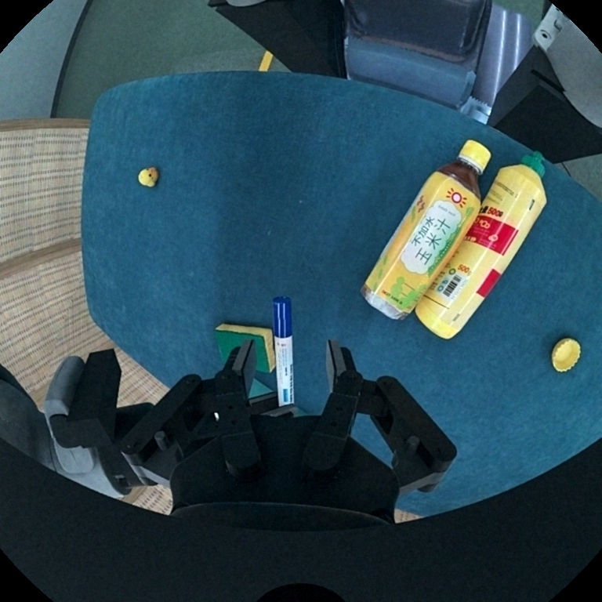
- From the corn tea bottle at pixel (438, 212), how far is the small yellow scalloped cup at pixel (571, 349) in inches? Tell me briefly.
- Close to 11.2 inches.
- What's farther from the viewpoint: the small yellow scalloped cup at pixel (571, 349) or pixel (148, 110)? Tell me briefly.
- I think pixel (148, 110).
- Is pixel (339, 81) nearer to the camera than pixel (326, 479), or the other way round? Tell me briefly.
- Pixel (326, 479).
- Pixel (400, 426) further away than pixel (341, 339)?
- nope
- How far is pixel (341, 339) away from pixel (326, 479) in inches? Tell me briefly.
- They're about 11.6 inches apart.
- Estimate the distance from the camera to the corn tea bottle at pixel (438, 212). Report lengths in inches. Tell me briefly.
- About 8.5 inches from the camera.
